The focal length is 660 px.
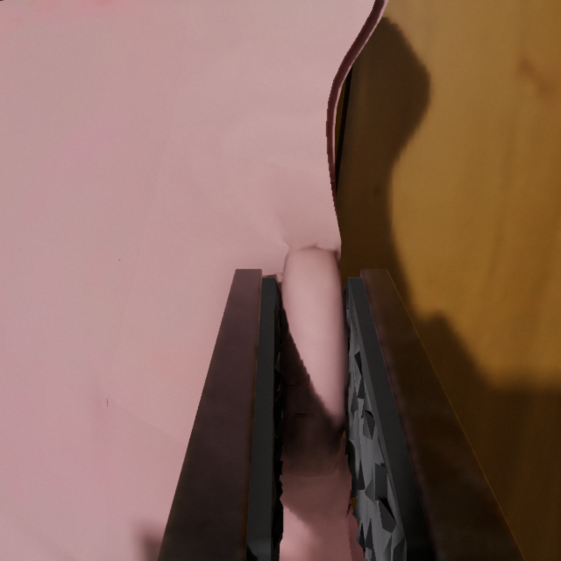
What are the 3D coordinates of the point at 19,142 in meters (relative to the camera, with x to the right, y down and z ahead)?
(-0.066, -0.035, 0.168)

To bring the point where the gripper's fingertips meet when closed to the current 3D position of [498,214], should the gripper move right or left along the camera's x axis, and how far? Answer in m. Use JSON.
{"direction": "right", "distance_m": 0.055}

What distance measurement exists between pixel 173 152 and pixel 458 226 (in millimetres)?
89

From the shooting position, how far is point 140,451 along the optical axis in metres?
0.137

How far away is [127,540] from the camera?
0.508 ft

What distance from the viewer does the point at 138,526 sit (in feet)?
0.491

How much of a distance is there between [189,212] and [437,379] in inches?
2.68

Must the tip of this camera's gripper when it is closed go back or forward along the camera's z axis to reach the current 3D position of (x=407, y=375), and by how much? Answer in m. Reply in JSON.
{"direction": "back", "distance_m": 0.030}

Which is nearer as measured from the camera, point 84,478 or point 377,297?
point 377,297

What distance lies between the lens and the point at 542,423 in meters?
0.192

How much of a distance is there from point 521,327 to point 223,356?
134 mm

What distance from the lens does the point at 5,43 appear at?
0.173 meters

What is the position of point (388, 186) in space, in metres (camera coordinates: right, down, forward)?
(0.030, -0.026, 0.185)

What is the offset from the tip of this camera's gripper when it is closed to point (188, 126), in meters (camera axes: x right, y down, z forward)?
(-0.023, -0.040, 0.028)

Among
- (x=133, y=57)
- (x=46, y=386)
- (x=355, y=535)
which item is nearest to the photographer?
(x=355, y=535)

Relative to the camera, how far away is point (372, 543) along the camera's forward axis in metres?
0.071

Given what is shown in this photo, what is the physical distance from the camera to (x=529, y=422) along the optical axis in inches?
7.58

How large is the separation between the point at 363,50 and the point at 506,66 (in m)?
0.038

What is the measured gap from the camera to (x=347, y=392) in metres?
0.093

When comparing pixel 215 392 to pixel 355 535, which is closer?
pixel 215 392

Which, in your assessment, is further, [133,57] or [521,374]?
[521,374]

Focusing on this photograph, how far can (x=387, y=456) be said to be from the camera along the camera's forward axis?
6.2 centimetres

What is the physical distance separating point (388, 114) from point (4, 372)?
0.405 feet

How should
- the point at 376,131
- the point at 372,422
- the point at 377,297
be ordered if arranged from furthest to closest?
the point at 376,131
the point at 377,297
the point at 372,422

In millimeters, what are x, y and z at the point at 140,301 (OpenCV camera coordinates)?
(-29, 4, 135)

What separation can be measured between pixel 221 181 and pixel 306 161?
0.017 meters

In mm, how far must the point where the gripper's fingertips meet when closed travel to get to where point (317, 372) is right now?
16
